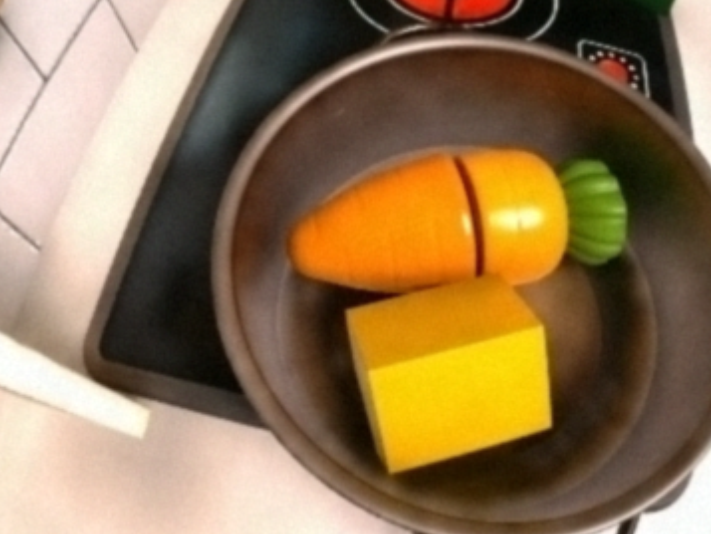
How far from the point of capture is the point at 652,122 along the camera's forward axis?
0.424 feet

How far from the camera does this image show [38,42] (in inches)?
6.50

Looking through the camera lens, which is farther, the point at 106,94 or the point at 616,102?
the point at 106,94

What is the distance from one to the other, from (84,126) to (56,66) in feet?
0.098

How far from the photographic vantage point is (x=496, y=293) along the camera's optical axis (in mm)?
132

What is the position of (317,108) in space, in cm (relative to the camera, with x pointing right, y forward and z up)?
(-0.9, 13.9, 4.0)

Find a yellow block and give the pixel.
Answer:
(439, 359)

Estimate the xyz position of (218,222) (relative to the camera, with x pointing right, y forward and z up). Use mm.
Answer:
(-29, 120, 10)

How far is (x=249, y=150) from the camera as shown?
5.02 inches

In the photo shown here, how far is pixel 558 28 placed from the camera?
214 mm

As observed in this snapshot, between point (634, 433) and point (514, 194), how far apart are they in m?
0.069

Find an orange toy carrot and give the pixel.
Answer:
(359, 238)

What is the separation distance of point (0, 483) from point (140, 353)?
0.068 meters

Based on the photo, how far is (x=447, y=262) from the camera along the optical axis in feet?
0.448

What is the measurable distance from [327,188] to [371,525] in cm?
9.7

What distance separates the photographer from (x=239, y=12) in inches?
8.94

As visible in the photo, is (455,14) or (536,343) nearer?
(536,343)

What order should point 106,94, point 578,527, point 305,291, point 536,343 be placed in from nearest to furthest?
point 578,527, point 536,343, point 305,291, point 106,94

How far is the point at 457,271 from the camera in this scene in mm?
138
